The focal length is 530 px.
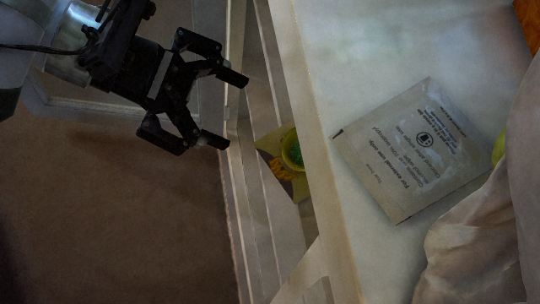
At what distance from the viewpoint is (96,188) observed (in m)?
1.37

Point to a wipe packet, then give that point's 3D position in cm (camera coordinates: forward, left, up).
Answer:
[409, 171], at (29.9, -7.9, -1.1)

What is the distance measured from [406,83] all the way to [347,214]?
0.10m

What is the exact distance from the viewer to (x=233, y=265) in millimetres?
1326

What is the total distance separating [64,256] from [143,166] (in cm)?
29.5

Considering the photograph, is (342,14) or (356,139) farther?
(342,14)

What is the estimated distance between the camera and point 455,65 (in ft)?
1.10

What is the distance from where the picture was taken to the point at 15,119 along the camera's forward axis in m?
1.43

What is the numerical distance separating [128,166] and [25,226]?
28.9cm

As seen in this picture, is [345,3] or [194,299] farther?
[194,299]

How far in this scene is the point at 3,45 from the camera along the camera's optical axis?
1.452ft

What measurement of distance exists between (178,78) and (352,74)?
1.084 ft

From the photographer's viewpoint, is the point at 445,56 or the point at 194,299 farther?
the point at 194,299

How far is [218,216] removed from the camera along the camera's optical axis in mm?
1372

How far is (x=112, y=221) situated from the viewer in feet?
4.41

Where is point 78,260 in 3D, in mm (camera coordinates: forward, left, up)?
(1298, 470, -266)

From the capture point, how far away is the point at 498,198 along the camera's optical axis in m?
0.23

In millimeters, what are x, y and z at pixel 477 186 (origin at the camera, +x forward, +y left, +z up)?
(304, -119, -20)
